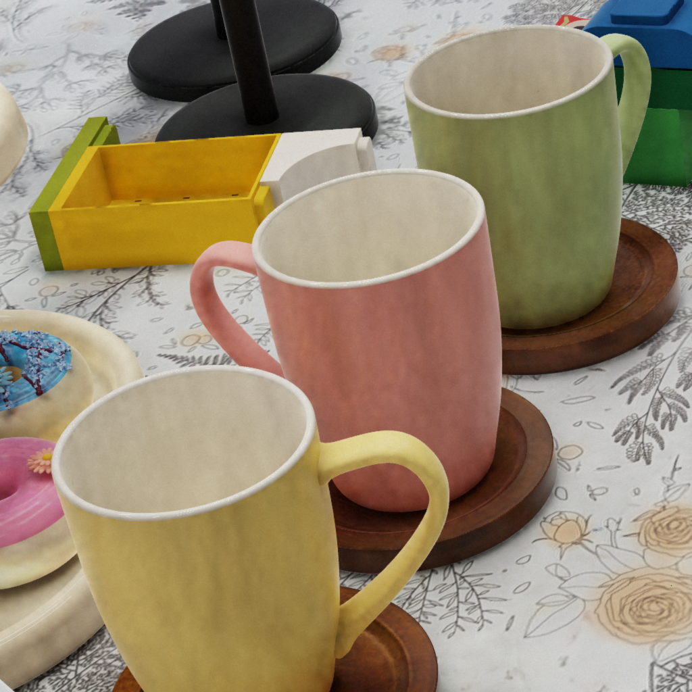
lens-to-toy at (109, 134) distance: 105.8 centimeters.
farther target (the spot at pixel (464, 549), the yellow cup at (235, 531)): The spot at pixel (464, 549).
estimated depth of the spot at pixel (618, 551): 76.0 centimeters.
